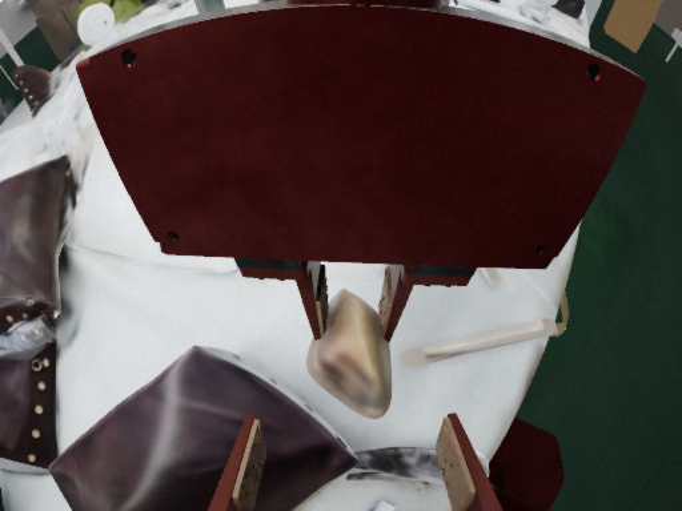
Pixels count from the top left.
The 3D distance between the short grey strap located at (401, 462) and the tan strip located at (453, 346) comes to 0.146 m.
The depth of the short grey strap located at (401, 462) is 0.267 m.
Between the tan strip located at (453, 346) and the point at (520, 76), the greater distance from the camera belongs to the tan strip located at (453, 346).
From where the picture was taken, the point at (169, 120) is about 0.062 m away.
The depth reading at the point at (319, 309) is 0.142 m.
